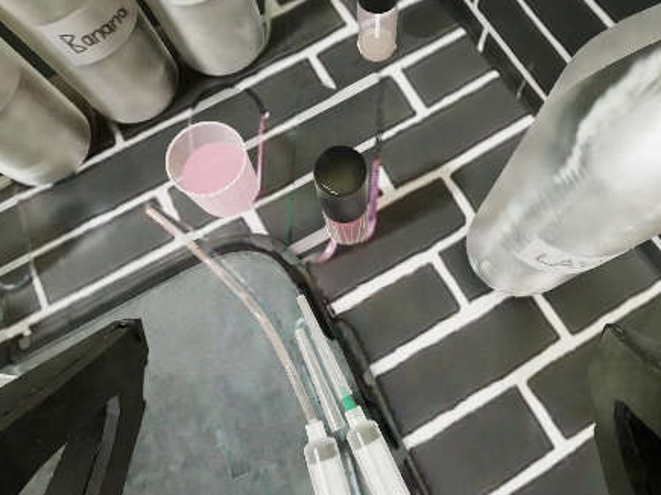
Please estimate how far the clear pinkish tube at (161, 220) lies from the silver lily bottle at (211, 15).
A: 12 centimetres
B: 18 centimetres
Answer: A
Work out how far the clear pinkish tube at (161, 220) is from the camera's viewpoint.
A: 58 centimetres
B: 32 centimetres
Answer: B
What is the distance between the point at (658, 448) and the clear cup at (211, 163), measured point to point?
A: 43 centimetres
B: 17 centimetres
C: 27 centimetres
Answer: C
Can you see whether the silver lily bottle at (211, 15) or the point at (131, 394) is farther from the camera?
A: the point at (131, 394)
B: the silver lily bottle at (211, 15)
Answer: B
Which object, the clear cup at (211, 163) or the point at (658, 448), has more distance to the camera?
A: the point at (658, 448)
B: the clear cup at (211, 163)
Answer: B
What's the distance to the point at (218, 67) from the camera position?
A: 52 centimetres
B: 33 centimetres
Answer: B
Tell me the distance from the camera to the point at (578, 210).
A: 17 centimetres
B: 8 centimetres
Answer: A
